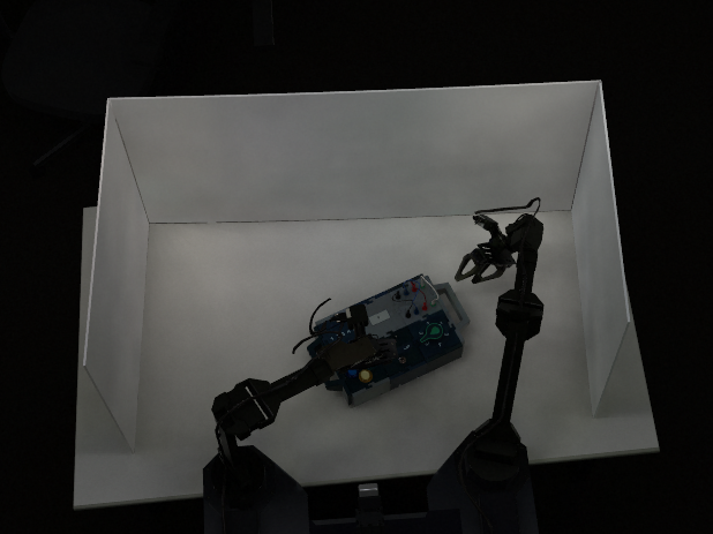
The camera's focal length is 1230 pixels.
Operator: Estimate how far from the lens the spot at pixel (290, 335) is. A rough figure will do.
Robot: 316 centimetres
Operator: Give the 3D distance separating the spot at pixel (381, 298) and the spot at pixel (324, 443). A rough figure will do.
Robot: 39 centimetres
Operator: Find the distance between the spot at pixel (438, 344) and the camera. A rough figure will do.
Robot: 305 centimetres
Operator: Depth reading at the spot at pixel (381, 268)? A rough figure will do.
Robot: 323 centimetres
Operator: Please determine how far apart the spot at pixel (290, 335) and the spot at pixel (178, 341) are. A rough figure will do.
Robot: 29 centimetres
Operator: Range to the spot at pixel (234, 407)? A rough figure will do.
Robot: 248 centimetres
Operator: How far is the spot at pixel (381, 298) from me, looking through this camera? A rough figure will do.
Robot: 310 centimetres
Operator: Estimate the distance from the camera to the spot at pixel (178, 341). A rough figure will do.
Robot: 316 centimetres
